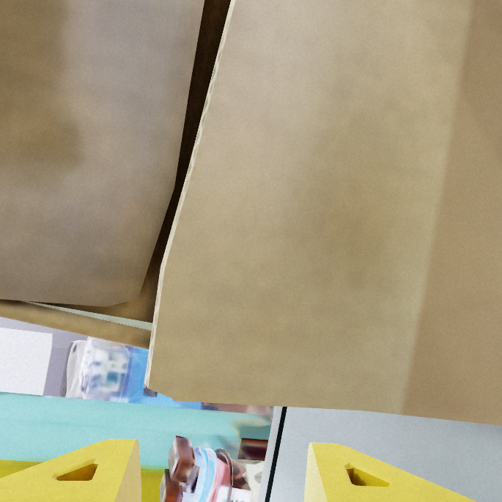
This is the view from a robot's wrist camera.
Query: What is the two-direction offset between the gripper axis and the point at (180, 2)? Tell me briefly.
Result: 0.009 m to the left and 0.059 m up.
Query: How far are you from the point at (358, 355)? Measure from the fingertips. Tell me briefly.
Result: 0.043 m, roughly.
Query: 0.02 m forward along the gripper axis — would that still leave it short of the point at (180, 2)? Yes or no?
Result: Yes.
